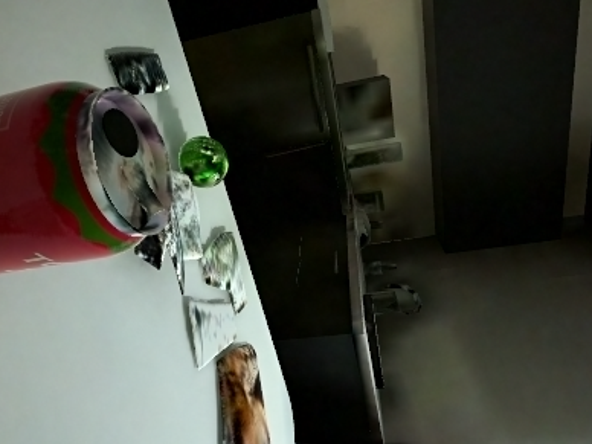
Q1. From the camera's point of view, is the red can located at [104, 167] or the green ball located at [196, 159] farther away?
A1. green ball

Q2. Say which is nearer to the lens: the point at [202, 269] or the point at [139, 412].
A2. point at [139, 412]

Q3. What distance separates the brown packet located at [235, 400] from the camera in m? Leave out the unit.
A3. 0.495

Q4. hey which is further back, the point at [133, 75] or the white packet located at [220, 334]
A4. white packet located at [220, 334]

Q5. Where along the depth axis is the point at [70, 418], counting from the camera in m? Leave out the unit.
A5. 0.256

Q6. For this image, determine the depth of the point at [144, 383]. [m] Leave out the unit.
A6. 0.341

